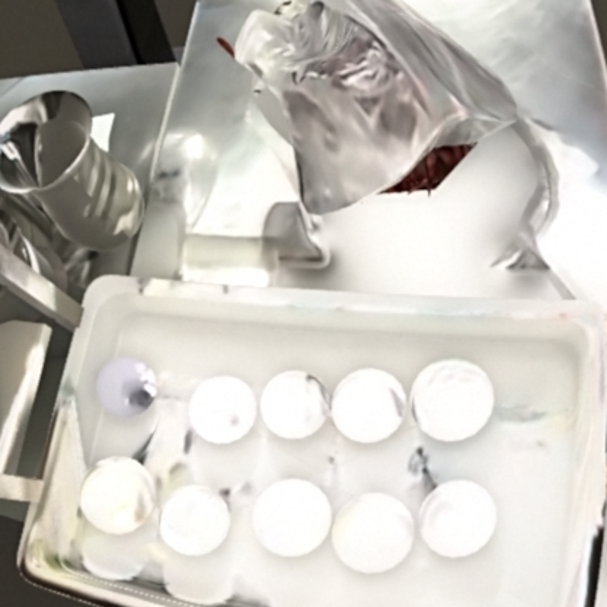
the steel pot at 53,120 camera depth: 28 inches
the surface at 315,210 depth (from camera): 28 inches
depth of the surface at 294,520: 24 inches
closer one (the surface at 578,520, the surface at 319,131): the surface at 578,520
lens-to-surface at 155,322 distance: 30 inches
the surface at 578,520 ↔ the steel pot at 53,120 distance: 28 inches
